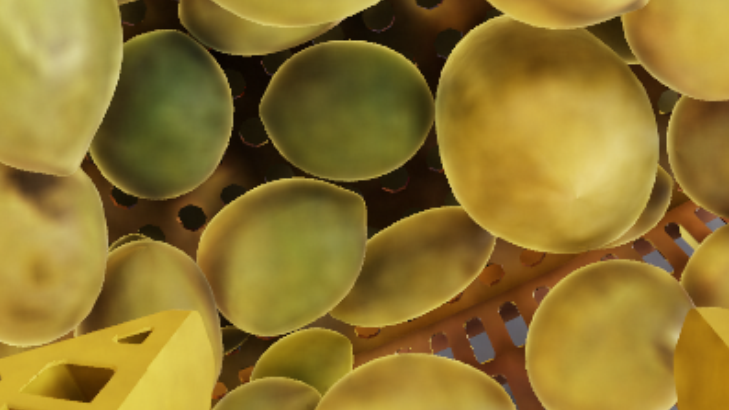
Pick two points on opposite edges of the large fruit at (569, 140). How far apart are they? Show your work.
Actual span ≈ 6.6 cm
Edge pixels: (435, 118), (658, 156)
Span in pixels = sqrt((658 - 435)^2 + (156 - 118)^2) = 226 px
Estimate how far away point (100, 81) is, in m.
0.136
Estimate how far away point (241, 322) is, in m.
0.199
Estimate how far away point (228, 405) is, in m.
0.201
